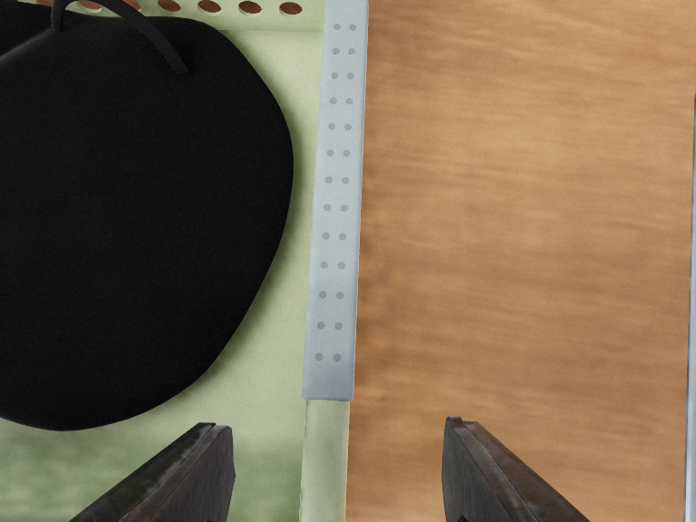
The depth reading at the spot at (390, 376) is 19.3 cm.
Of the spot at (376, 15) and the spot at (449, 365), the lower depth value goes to the spot at (449, 365).
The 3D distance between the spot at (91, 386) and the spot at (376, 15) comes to 17.8 cm.
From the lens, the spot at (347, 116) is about 12.8 cm away.
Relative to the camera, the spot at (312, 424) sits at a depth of 11.3 cm.
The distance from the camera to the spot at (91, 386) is 17.4 cm.
